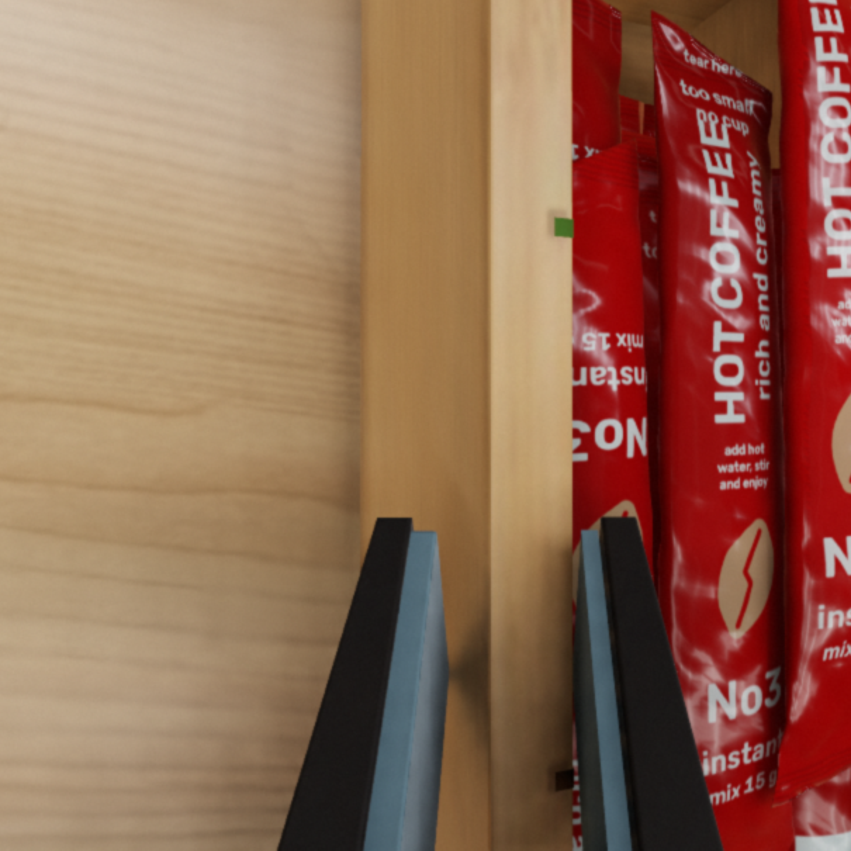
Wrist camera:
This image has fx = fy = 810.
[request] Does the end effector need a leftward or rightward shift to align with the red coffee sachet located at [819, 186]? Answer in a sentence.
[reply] With respect to the fingers, the red coffee sachet located at [819, 186] is located on the right.
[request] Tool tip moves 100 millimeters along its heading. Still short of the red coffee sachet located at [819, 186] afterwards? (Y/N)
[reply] N
